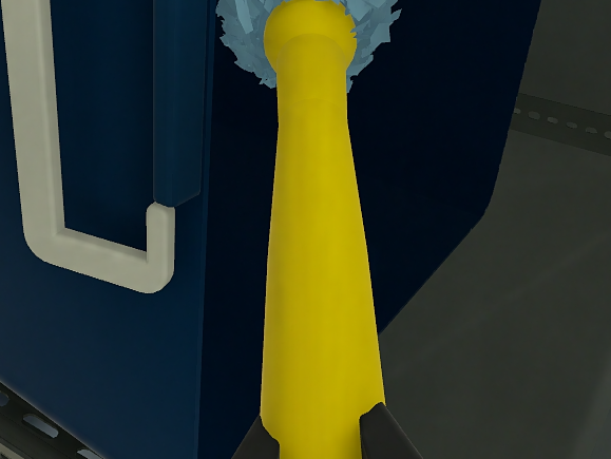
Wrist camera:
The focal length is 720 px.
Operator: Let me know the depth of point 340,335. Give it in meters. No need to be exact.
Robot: 0.11
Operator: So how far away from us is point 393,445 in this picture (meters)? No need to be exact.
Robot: 0.09
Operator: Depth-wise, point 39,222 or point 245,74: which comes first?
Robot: point 39,222
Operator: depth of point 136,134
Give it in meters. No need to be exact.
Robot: 0.21
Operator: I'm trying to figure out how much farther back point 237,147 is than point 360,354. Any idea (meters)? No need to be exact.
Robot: 0.50
